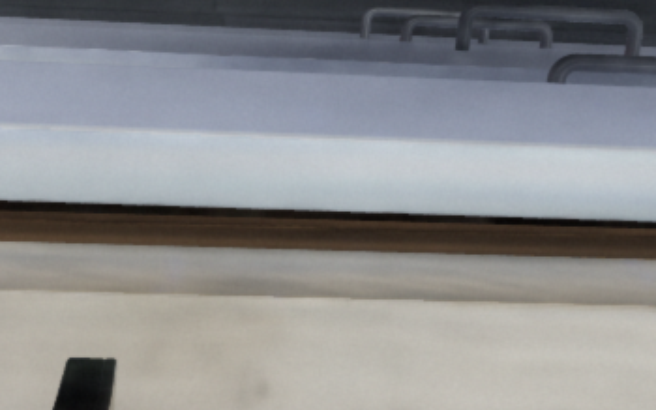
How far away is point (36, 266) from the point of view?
0.213 m

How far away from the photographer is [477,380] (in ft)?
0.713

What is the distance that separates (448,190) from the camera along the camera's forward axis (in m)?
0.261

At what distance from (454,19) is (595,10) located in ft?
0.474

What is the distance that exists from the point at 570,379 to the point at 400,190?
63 mm

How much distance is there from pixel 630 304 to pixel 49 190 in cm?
13.1

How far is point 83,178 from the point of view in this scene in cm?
24.6

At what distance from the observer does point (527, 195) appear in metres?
0.265

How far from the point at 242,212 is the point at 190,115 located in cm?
2.9

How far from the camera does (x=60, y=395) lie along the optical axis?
0.139 metres

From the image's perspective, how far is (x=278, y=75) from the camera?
0.376 m

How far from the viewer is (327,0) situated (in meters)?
1.046

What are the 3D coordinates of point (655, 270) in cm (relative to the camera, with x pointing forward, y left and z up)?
(24.6, -7.3, -1.5)

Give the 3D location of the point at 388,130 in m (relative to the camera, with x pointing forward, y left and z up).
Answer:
(0.272, -0.015, 0.019)
